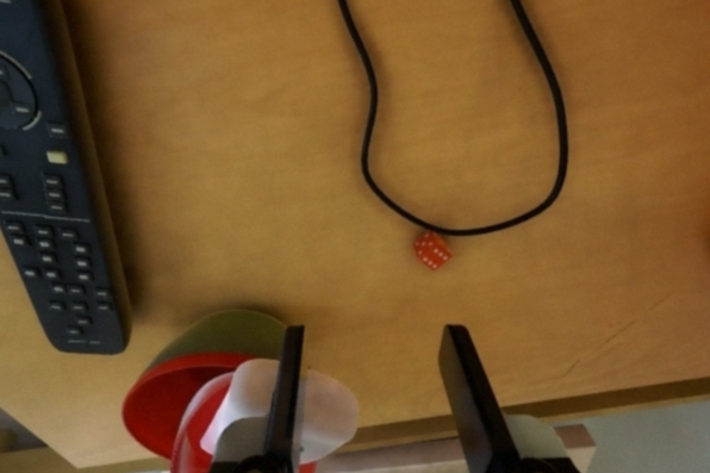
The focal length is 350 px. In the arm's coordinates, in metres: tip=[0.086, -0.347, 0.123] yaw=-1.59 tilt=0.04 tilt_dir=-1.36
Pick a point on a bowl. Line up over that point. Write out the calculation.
Bowl: at (254, 341)
Spot straight below the gripper: (354, 199)
Error right in the picture ≈ -0.059 m
Error up in the picture ≈ -0.073 m
Picture right, in the arm's axes = (cos(yaw), sin(yaw)) = (cos(-1.59), sin(-1.59)) = (-0.019, -1.000)
Picture up, in the arm's axes = (-sin(yaw), cos(yaw)) = (1.000, -0.019)
Move = error right × picture right + error up × picture up = -0.059 × (-0.019, -1.000) + (-0.073) × (1.000, -0.019) = (-0.072, 0.060) m
Goal = tip + move = (0.086, -0.347) + (-0.072, 0.060) = (0.014, -0.287) m
Distance to move = √((-0.072)² + 0.060²) = 0.094 m
Lined up already (within 0.02 m)? 0.094 ≥ 0.02, so no
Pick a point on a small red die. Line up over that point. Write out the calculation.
Small red die: at (435, 256)
Spot straight below the gripper: (354, 199)
Error right in the picture ≈ 0.048 m
Error up in the picture ≈ -0.030 m
Picture right, in the arm's axes = (cos(yaw), sin(yaw)) = (cos(-1.59), sin(-1.59)) = (-0.019, -1.000)
Picture up, in the arm's axes = (-sin(yaw), cos(yaw)) = (1.000, -0.019)
Move = error right × picture right + error up × picture up = 0.048 × (-0.019, -1.000) + (-0.030) × (1.000, -0.019) = (-0.031, -0.047) m
Goal = tip + move = (0.086, -0.347) + (-0.031, -0.047) = (0.055, -0.394) m
Distance to move = √((-0.031)² + (-0.047)²) = 0.056 m
Lined up already (within 0.02 m)? 0.056 ≥ 0.02, so no
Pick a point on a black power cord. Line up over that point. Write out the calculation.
Black power cord: at (547, 203)
Spot straight below the gripper: (354, 199)
Error right in the picture ≈ 0.091 m
Error up in the picture ≈ 0.016 m
Picture right, in the arm's axes = (cos(yaw), sin(yaw)) = (cos(-1.59), sin(-1.59)) = (-0.019, -1.000)
Picture up, in the arm's axes = (-sin(yaw), cos(yaw)) = (1.000, -0.019)
Move = error right × picture right + error up × picture up = 0.091 × (-0.019, -1.000) + 0.016 × (1.000, -0.019) = (0.014, -0.091) m
Goal = tip + move = (0.086, -0.347) + (0.014, -0.091) = (0.100, -0.438) m
Distance to move = √(0.014² + (-0.091)²) = 0.092 m
Lined up already (within 0.02 m)? 0.092 ≥ 0.02, so no
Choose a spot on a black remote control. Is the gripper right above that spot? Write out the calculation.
Black remote control: at (89, 312)
Spot straight below the gripper: (354, 199)
Error right in the picture ≈ -0.152 m
Error up in the picture ≈ -0.055 m
Picture right, in the arm's axes = (cos(yaw), sin(yaw)) = (cos(-1.59), sin(-1.59)) = (-0.019, -1.000)
Picture up, in the arm's axes = (-sin(yaw), cos(yaw)) = (1.000, -0.019)
Move = error right × picture right + error up × picture up = -0.152 × (-0.019, -1.000) + (-0.055) × (1.000, -0.019) = (-0.052, 0.153) m
Goal = tip + move = (0.086, -0.347) + (-0.052, 0.153) = (0.034, -0.194) m
Distance to move = √((-0.052)² + 0.153²) = 0.162 m
Lined up (within 0.02 m)? 0.162 ≥ 0.02, so no
